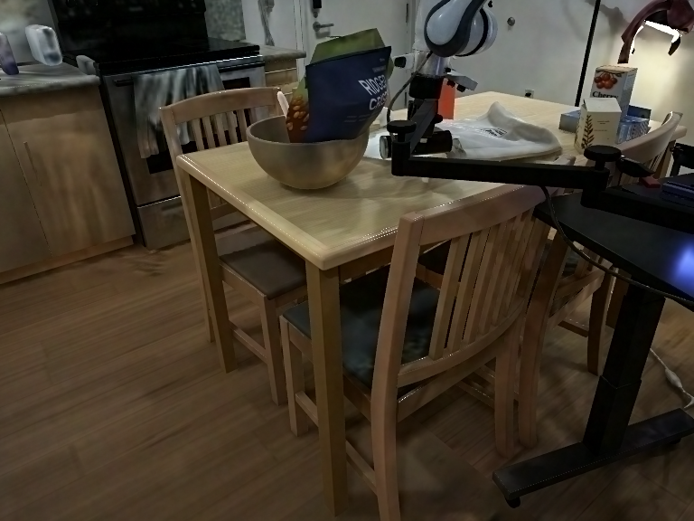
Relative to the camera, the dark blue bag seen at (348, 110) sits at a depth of 101 centimeters.
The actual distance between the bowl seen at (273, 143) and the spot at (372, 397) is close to 55 centimeters.
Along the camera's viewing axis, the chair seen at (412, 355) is 115 centimeters out.
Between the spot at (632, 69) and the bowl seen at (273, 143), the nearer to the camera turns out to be the bowl seen at (273, 143).
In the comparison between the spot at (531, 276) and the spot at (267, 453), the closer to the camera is the spot at (531, 276).
